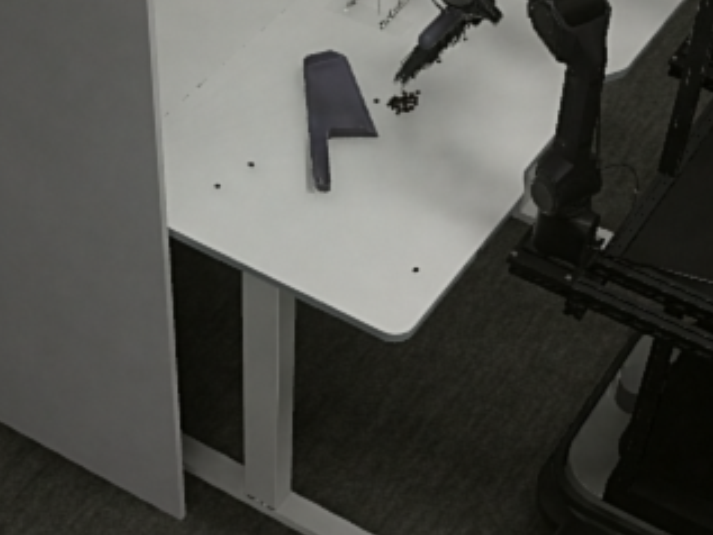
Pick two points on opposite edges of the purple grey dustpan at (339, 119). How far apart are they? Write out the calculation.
Actual size ≈ 10.9 cm
Edge pixels: (308, 123), (370, 117)
Size in pixels = √((370 − 308)² + (123 − 117)²) = 62 px
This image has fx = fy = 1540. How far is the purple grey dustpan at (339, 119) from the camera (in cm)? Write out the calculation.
Depth = focal length × actual size / size in pixels = 1540 × 10.9 / 62 = 270.7 cm
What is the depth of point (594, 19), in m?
2.14
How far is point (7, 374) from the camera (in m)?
2.97
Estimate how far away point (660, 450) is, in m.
2.75
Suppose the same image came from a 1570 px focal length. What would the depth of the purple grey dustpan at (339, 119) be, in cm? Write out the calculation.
Depth = focal length × actual size / size in pixels = 1570 × 10.9 / 62 = 276.0 cm
